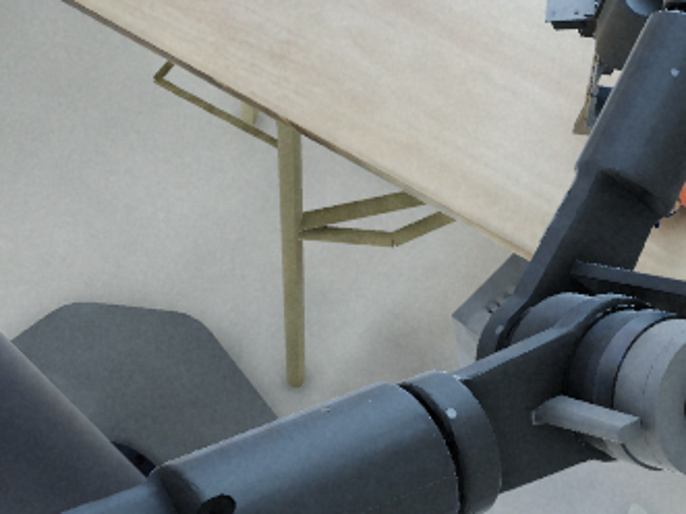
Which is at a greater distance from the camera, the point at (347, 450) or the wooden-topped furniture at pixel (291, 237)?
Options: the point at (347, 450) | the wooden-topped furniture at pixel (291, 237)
the wooden-topped furniture at pixel (291, 237)
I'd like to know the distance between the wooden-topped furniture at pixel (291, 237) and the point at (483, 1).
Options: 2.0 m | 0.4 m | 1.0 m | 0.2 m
0.4 m
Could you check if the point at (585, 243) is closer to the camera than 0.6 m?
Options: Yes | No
No
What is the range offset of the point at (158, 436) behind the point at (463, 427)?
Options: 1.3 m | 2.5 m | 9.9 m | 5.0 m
1.3 m
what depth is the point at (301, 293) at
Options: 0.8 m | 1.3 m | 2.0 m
2.0 m
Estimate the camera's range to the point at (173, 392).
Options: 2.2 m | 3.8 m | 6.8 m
2.2 m
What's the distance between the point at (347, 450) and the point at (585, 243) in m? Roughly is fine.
0.2 m
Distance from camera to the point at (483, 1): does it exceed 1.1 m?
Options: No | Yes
Yes
